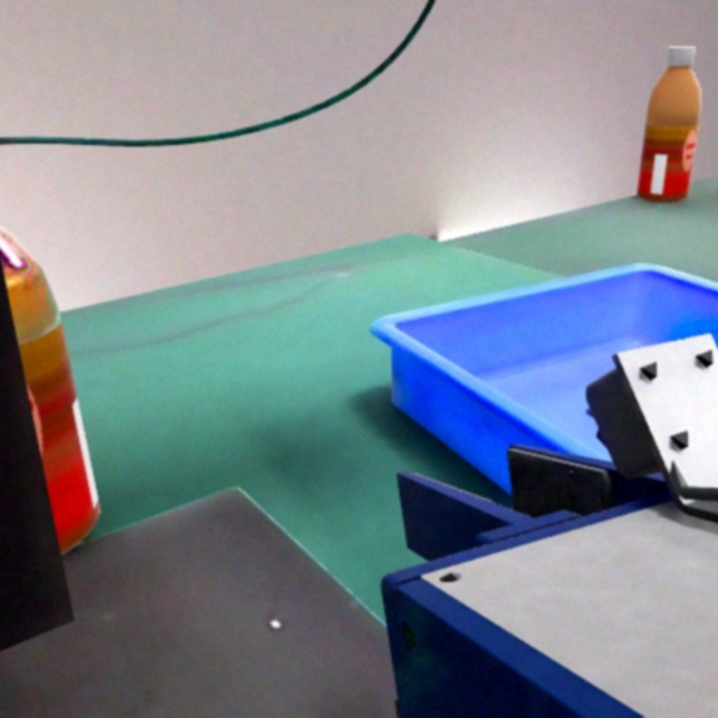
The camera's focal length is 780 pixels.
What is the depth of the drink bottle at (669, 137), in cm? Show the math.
True span ≈ 19.6 cm
Opposite edges: (660, 203), (683, 46)
Span in pixels = √((683 − 660)² + (203 − 46)²) = 159 px
Distance from the camera = focal length × true span ÷ span in pixels = 780 × 19.6 ÷ 159 = 96.2 cm
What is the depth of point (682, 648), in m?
0.11
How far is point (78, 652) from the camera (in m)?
0.33
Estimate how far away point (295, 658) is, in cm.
32.2
